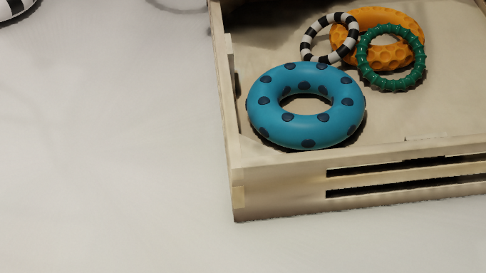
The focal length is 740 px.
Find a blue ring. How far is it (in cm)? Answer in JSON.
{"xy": [267, 96], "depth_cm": 59.6}
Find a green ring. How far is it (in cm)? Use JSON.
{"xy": [365, 38], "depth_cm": 65.1}
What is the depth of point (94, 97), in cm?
64.4
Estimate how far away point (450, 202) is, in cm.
54.2
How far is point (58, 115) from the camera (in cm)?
62.4
